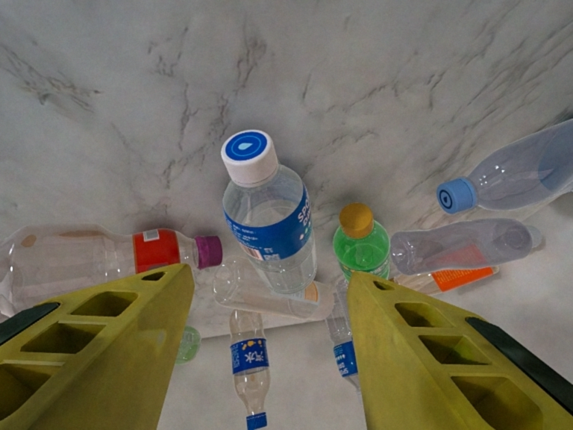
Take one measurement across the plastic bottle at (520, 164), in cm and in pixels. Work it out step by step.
Physical size ≈ 5.8 cm
Endpoints: (512, 142), (535, 204)
Size in pixels = √((535 - 512)² + (204 - 142)²) = 66 px
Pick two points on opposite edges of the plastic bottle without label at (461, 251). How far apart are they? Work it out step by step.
Physical size ≈ 6.0 cm
Endpoints: (457, 221), (464, 269)
Size in pixels = √((464 - 457)² + (269 - 221)²) = 49 px
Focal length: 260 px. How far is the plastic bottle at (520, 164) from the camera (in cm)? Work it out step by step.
Depth = focal length · physical size / size in pixels = 260 · 5.8 / 66 = 22.8 cm
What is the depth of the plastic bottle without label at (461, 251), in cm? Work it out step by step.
Depth = focal length · physical size / size in pixels = 260 · 6.0 / 49 = 31.8 cm
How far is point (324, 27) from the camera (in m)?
0.14
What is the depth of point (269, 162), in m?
0.15
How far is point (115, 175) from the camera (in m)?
0.18
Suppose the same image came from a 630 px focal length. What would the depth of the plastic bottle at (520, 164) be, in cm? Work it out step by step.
Depth = focal length · physical size / size in pixels = 630 · 5.8 / 66 = 55.4 cm
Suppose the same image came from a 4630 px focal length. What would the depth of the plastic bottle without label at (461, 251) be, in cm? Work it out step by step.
Depth = focal length · physical size / size in pixels = 4630 · 6.0 / 49 = 566.9 cm
